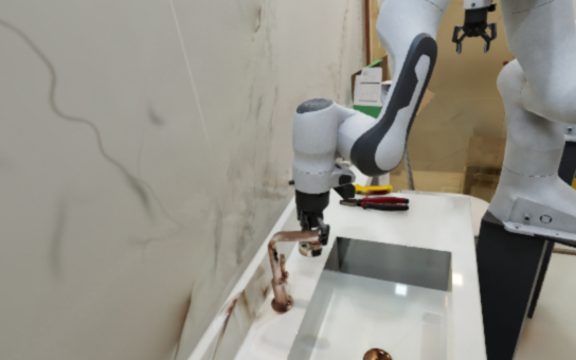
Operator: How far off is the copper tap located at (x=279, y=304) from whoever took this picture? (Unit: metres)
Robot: about 0.756m
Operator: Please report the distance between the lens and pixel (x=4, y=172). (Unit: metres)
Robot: about 0.299m
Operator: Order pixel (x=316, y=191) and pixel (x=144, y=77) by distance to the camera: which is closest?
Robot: pixel (x=144, y=77)
